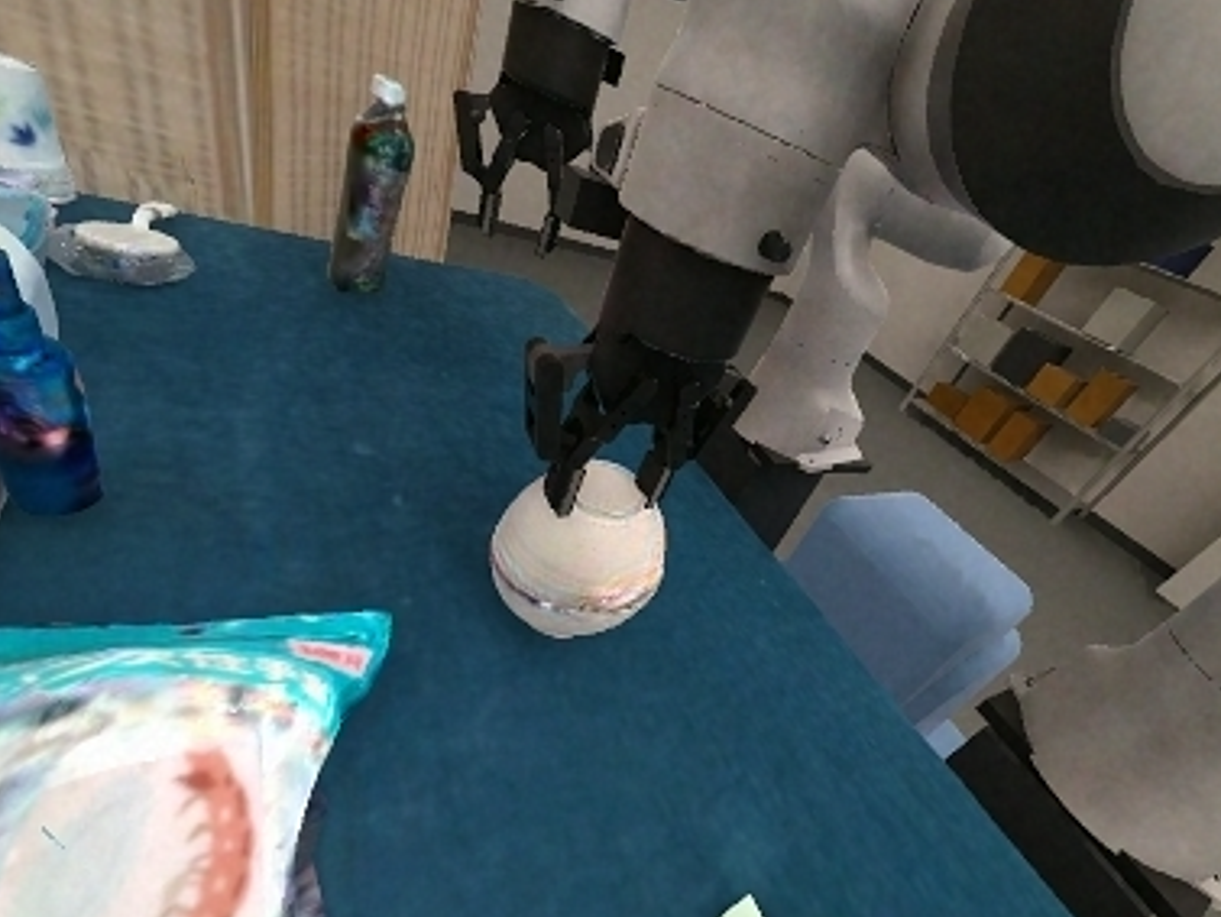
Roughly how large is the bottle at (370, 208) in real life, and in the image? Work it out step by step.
True size ~ 21.0 cm
Endpoints: (358, 288), (388, 101)
Size in pixels = sqrt((388 - 358)**2 + (288 - 101)**2) = 189 px
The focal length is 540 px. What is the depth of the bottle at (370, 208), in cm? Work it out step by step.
Distance = focal length * true size / size in pixels = 540 * 21.0 / 189 = 60.0 cm
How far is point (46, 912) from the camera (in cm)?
16.1
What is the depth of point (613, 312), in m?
0.253
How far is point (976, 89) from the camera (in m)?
0.134
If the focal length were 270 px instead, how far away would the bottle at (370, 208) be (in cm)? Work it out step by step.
Distance = focal length * true size / size in pixels = 270 * 21.0 / 189 = 30.0 cm
